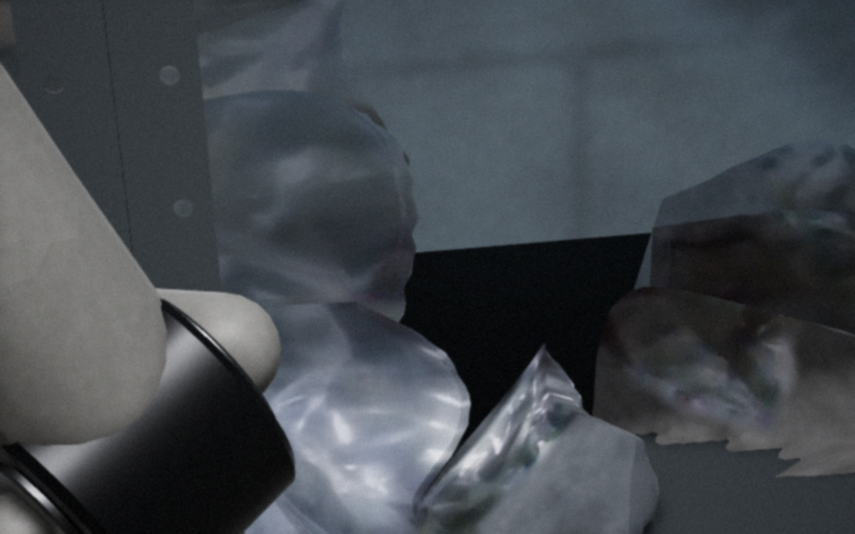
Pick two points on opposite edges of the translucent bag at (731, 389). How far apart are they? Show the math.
True span ≈ 7.7 cm
Edges: (718, 440), (753, 307)
Span in the image = √((753 − 718)² + (440 − 307)²) = 138 px
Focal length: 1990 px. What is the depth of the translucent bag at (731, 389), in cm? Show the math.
Depth = focal length × true span / span in the image = 1990 × 7.7 / 138 = 111.0 cm
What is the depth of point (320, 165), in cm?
100.8
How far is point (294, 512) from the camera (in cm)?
99.5
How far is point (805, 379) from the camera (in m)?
1.057
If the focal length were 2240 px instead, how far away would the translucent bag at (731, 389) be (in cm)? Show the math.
Depth = focal length × true span / span in the image = 2240 × 7.7 / 138 = 125.0 cm
